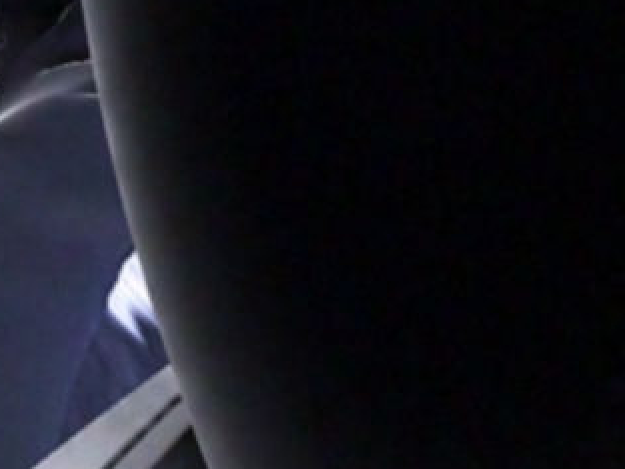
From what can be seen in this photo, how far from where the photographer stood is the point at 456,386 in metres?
0.023

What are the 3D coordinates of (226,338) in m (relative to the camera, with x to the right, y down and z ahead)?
(-0.004, 0.004, 0.028)

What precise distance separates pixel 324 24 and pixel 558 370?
0.045 ft

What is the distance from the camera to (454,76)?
18 millimetres

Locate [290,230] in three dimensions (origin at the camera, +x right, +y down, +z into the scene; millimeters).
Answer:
(-1, 0, 23)

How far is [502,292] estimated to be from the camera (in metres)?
0.021

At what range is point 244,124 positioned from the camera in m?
0.022

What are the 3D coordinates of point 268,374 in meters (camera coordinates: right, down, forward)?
(-0.002, 0.006, 0.028)

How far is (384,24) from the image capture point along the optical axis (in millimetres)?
18

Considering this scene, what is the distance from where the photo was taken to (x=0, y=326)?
0.216 metres

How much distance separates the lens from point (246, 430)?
3.1cm

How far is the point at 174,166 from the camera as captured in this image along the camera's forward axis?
0.084 feet

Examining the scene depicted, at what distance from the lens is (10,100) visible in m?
0.340
